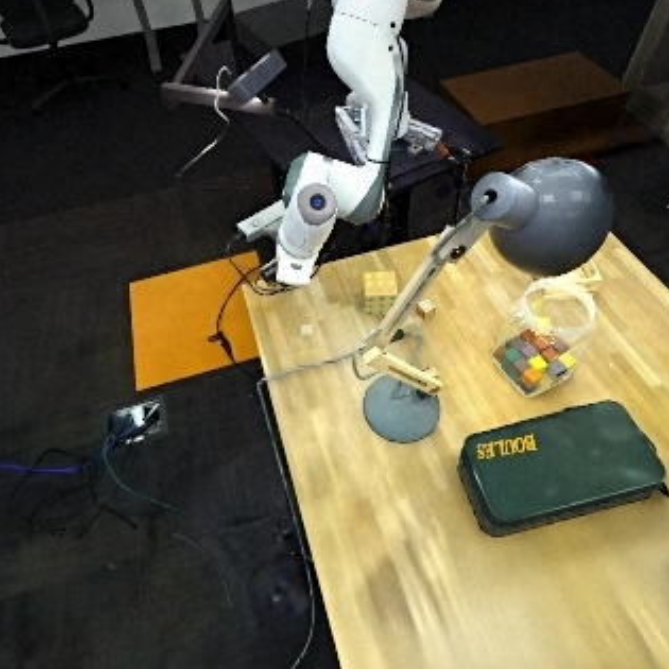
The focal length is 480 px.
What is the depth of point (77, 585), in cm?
144.0
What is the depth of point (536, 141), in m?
2.359
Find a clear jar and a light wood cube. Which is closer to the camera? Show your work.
Clear jar: at (536, 366), depth ≈ 85.1 cm
Light wood cube: at (376, 298), depth ≈ 102.2 cm
Depths: 85.1 < 102.2
Closer to the camera: clear jar
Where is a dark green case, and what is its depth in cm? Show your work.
Pixel: (512, 495)
Edges: (465, 489), (652, 443)
Size in pixels = √((652 - 465)² + (489 - 443)²) = 193 px
Actual size ≈ 30.7 cm
Depth = focal length × actual size / size in pixels = 480 × 30.7 / 193 = 76.4 cm
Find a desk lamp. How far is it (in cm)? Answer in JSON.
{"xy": [527, 215], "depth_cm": 54.4}
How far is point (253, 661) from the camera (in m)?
1.297
